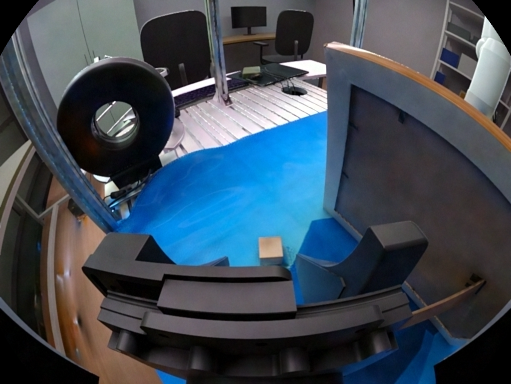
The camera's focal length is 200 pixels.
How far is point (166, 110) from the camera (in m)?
0.321
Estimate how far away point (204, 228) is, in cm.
30.8
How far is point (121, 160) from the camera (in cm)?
32.7
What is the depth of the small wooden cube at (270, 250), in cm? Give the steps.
Actual size ~ 3.0 cm
Edges: (259, 251), (282, 250)
Size in pixels = sqrt((282 - 259)**2 + (251 - 250)**2) = 23 px
Distance = focal length * actual size / size in pixels = 200 * 3.0 / 23 = 26.1 cm
